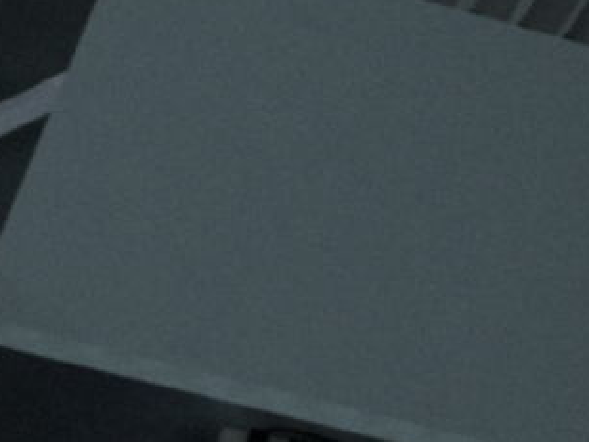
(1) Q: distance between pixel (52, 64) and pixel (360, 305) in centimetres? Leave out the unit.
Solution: 153.0
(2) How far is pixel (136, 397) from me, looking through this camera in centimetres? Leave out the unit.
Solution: 134.7
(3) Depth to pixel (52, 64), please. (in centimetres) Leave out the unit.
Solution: 191.7
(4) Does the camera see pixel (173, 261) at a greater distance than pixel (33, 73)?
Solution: No.
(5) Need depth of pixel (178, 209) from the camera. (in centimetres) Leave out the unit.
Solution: 60.5
